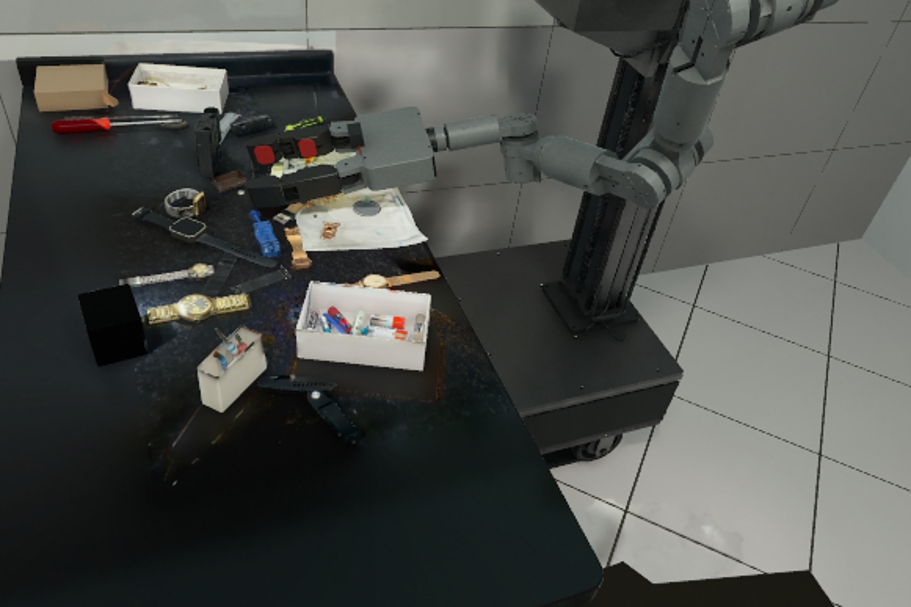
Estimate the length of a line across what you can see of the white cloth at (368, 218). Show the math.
Physical size ≈ 19.5 cm
Edges: (296, 224), (412, 215)
Size in pixels = √((412 − 296)² + (224 − 215)²) = 116 px
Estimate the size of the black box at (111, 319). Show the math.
Physical size ≈ 9.5 cm
Edges: (104, 288), (122, 360)
Size in pixels = √((122 − 104)² + (360 − 288)²) = 74 px
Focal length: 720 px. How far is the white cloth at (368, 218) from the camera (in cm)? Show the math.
Depth = focal length × physical size ÷ size in pixels = 720 × 19.5 ÷ 116 = 121.0 cm
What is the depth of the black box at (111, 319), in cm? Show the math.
Depth = focal length × physical size ÷ size in pixels = 720 × 9.5 ÷ 74 = 92.4 cm
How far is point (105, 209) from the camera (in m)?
1.155
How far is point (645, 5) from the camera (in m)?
1.079
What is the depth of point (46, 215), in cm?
112.4
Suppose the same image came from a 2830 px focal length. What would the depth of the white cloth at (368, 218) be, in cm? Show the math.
Depth = focal length × physical size ÷ size in pixels = 2830 × 19.5 ÷ 116 = 475.7 cm
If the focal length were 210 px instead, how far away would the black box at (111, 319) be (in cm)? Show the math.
Depth = focal length × physical size ÷ size in pixels = 210 × 9.5 ÷ 74 = 27.0 cm
